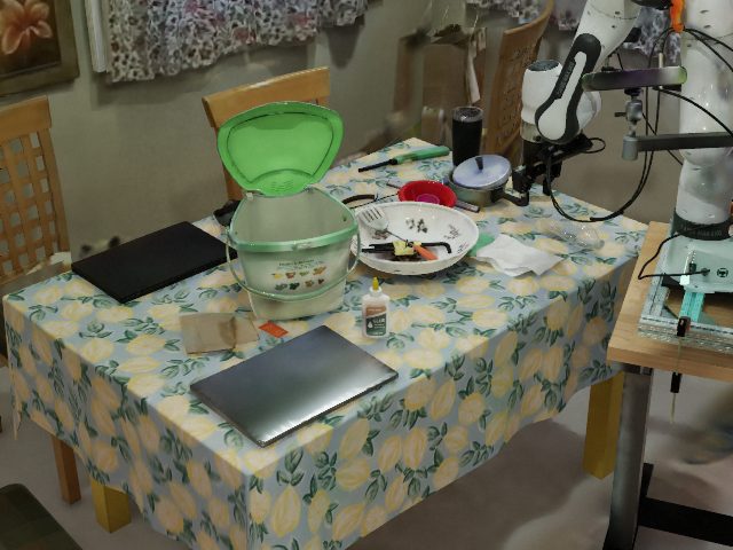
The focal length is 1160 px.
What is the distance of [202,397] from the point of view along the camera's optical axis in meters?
2.275

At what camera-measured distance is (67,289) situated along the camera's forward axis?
8.830 feet

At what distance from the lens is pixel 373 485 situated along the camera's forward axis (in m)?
2.363

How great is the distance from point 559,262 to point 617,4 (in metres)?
0.676

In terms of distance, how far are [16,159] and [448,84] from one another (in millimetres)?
1509

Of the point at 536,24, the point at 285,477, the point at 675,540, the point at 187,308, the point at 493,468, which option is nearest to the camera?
the point at 285,477

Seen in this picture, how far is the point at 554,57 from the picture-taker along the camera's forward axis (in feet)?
13.990

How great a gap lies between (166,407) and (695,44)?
1250 millimetres

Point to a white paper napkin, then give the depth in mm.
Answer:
(510, 249), 2825 mm

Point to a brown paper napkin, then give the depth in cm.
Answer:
[217, 330], 249.8 cm

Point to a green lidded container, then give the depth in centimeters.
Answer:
[297, 261], 247.9 centimeters

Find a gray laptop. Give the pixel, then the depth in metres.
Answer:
[318, 368], 2.364 metres

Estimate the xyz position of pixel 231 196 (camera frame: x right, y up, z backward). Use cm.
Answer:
(-38.7, 22.5, -332.9)

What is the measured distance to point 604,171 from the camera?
428.2 centimetres

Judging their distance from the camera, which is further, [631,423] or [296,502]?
[631,423]

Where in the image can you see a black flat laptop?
(160, 268)

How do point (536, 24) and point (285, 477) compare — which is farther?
point (536, 24)

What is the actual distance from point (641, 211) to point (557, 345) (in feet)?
5.536

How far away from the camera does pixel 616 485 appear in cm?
279.1

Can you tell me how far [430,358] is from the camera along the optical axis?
7.942 ft

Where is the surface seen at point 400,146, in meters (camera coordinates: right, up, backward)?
(0.100, 0.381, -3.426)

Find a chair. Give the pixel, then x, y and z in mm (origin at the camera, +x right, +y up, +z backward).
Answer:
(21,112), at (-951, 446, -3191)

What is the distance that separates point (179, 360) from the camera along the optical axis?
2.422m
